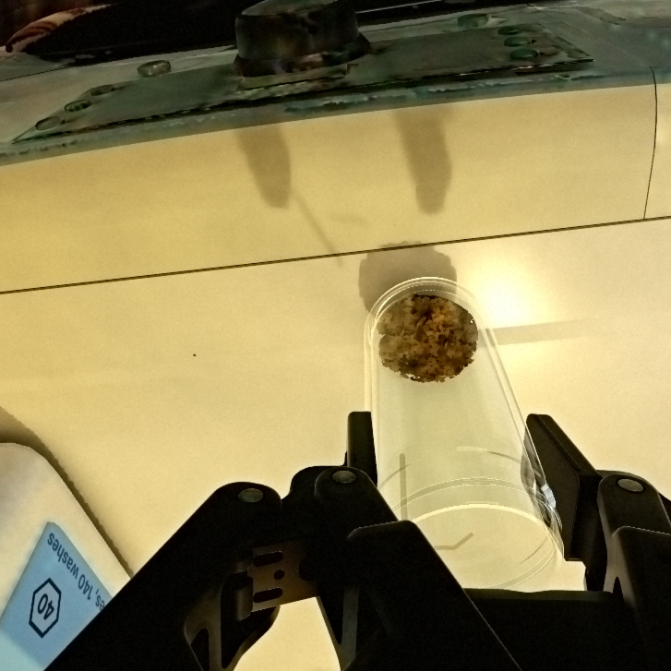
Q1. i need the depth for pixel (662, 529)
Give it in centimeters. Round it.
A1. 10 cm

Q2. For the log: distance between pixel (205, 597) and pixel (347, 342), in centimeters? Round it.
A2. 15 cm

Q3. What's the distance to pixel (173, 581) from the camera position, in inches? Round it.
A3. 4 in

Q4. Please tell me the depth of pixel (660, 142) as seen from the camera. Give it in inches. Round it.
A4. 7 in

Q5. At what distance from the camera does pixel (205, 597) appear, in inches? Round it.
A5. 4 in

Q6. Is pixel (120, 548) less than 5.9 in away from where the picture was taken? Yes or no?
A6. No

